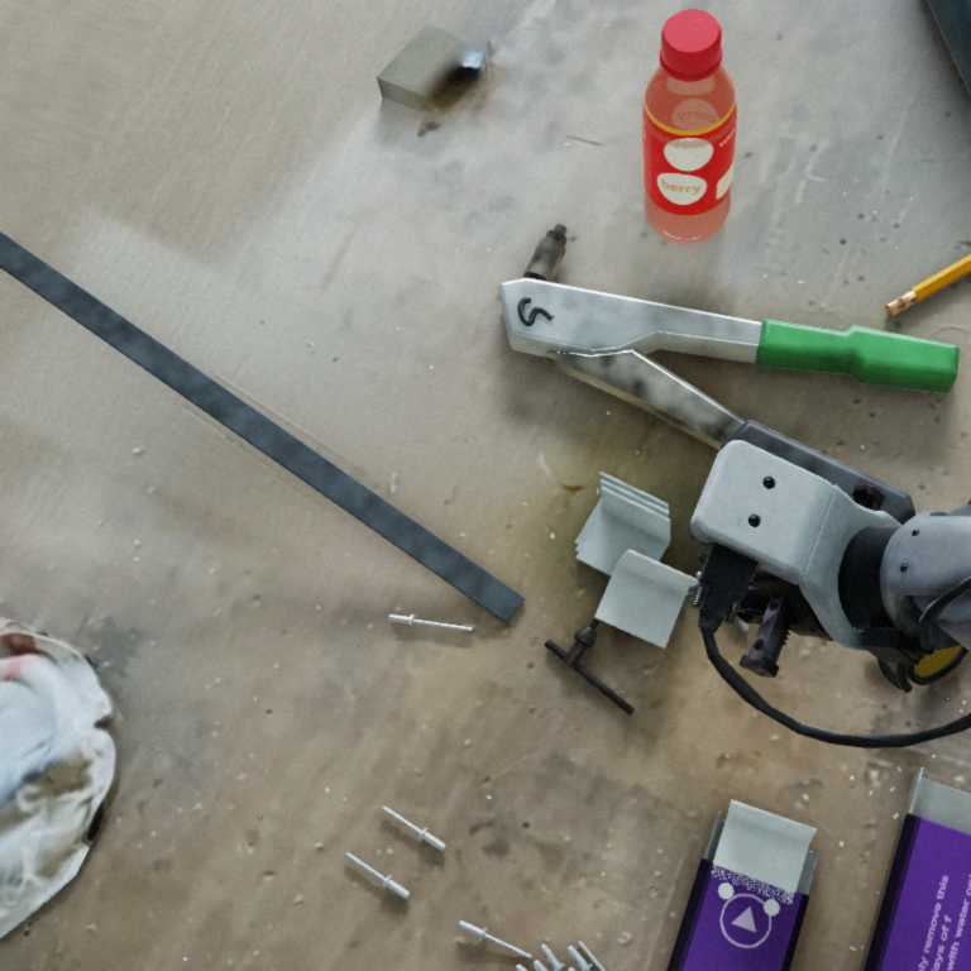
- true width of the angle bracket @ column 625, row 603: 42 mm
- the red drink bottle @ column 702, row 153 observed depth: 760 mm
